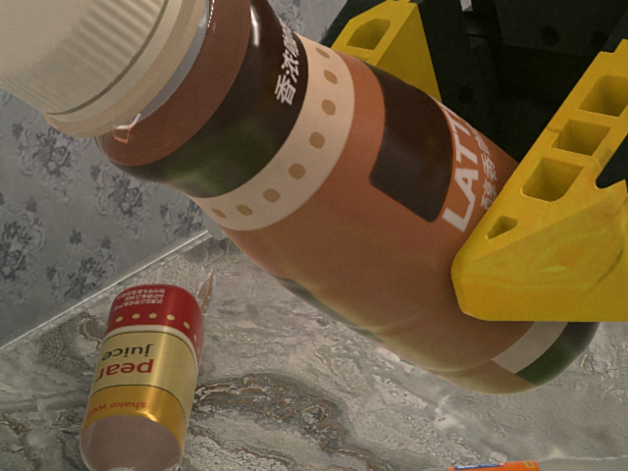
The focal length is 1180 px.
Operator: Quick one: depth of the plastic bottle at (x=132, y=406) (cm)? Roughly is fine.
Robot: 72 cm.
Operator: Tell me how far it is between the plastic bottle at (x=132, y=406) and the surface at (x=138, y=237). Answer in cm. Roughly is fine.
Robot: 31 cm.
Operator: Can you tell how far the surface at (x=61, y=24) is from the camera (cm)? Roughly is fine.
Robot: 19 cm.
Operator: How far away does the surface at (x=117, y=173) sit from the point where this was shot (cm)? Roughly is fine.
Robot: 97 cm.
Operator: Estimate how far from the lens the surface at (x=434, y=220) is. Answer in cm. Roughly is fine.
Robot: 25 cm.
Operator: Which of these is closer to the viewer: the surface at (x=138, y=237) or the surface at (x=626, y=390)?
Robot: The surface at (x=626, y=390).
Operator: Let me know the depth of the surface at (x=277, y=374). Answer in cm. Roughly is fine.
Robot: 83 cm.
